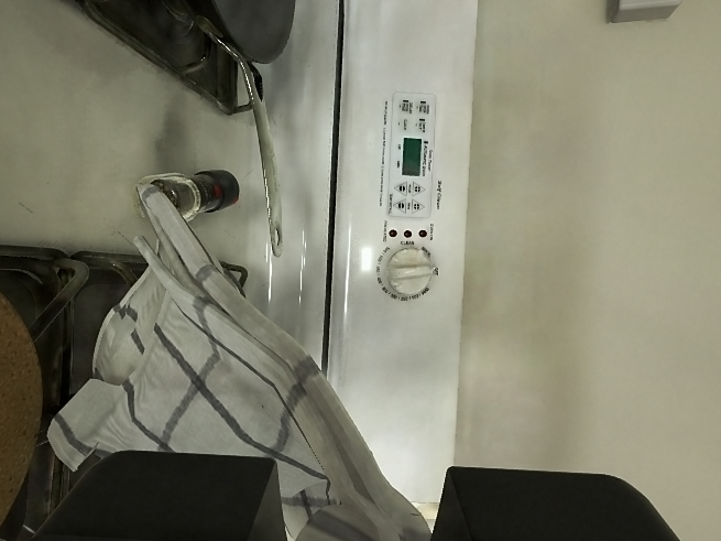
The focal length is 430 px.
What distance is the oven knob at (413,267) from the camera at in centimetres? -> Roughly 48.5 centimeters from the viewpoint.
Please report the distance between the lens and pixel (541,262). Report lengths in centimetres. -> 69.7 centimeters from the camera.
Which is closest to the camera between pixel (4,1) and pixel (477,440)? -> Pixel (4,1) is nearer.
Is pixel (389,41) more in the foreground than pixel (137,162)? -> no
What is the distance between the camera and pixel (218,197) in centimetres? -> Estimated at 41.6 centimeters.
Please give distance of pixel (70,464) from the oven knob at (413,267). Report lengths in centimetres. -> Looks like 36.2 centimeters.
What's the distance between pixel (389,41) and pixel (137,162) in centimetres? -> approx 32.1 centimeters
